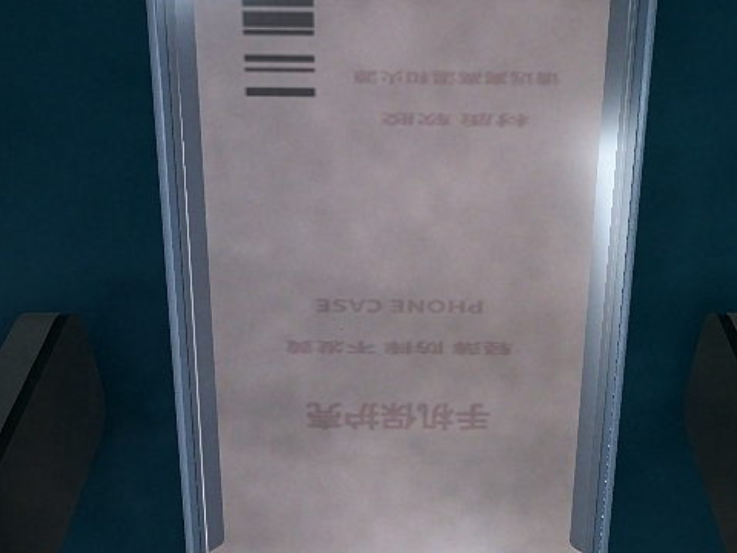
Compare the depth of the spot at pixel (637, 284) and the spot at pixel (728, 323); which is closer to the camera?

The spot at pixel (728, 323).

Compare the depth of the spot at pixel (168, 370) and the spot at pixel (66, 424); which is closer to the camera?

The spot at pixel (66, 424).

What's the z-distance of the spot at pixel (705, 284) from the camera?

Approximately 140 mm.

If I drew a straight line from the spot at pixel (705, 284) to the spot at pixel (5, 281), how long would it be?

Approximately 110 mm.

